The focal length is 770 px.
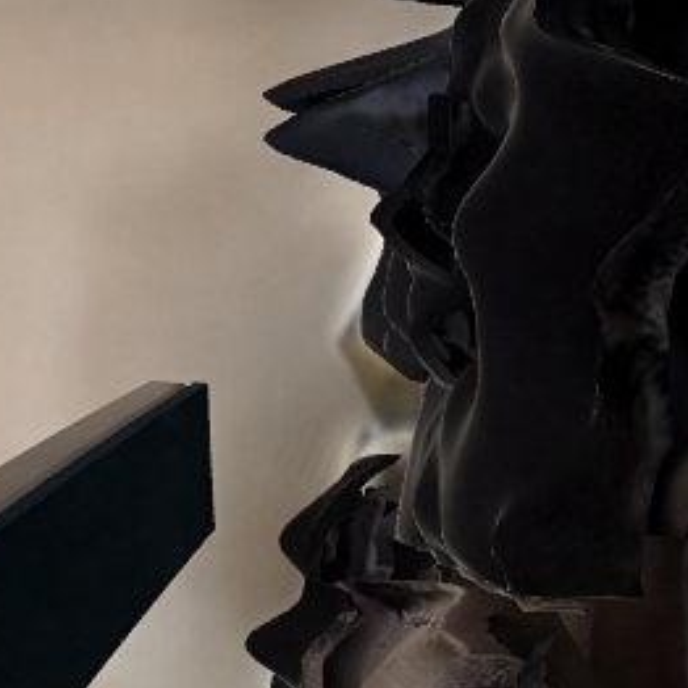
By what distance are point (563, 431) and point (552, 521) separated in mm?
17

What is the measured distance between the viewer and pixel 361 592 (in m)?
0.265

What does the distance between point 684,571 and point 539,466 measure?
3.84 inches

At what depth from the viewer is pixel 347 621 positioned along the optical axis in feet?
0.797

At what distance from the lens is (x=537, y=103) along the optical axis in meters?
0.149

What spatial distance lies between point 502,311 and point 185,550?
0.096 m

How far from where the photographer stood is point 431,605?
25.7 cm

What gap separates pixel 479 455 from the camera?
6.47 inches

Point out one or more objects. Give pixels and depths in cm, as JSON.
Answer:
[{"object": "black crumpled clothing", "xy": [542, 305], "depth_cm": 15.7}]

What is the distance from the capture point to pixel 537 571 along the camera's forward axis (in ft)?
0.464

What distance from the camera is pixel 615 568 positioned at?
134 mm

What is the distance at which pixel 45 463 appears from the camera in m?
0.068

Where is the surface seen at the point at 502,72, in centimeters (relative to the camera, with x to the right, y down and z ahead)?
(3.7, -6.9, 18.3)

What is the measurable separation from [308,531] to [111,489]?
0.229 meters

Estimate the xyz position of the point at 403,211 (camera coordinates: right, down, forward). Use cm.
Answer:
(1.7, -3.9, 22.5)
